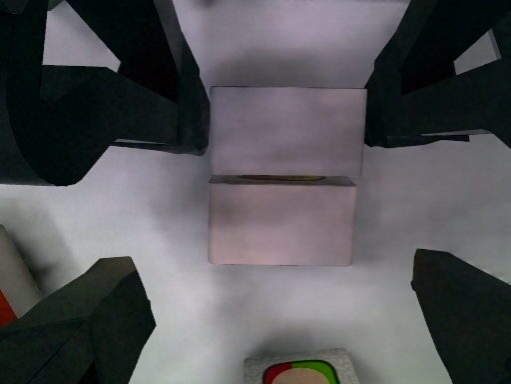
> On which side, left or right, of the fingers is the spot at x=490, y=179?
Right
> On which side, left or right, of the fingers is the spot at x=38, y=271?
Left
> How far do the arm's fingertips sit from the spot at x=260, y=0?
0.082 meters
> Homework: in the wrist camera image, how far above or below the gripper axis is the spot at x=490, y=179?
0.008 meters up
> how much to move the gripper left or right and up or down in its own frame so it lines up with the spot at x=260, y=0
0.005 meters left, 0.063 meters up
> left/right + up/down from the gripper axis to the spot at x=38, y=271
0.082 meters left, 0.022 meters down
